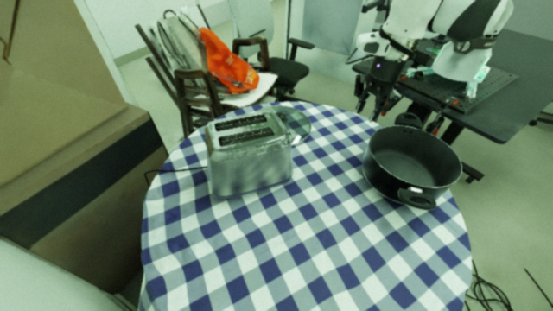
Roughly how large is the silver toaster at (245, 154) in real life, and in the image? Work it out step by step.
True size ~ 21.2 cm
Edges: (207, 162), (291, 145)
Apparent size = sqrt((291 - 207)**2 + (162 - 145)**2) = 86 px
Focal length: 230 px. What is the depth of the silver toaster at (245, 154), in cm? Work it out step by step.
Distance from the camera = focal length * true size / apparent size = 230 * 21.2 / 86 = 56.7 cm
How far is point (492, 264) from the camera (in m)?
1.271
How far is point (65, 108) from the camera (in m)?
0.733
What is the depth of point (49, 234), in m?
0.757
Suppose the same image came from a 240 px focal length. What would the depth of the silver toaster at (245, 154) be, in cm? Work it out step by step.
Distance from the camera = focal length * true size / apparent size = 240 * 21.2 / 86 = 59.2 cm
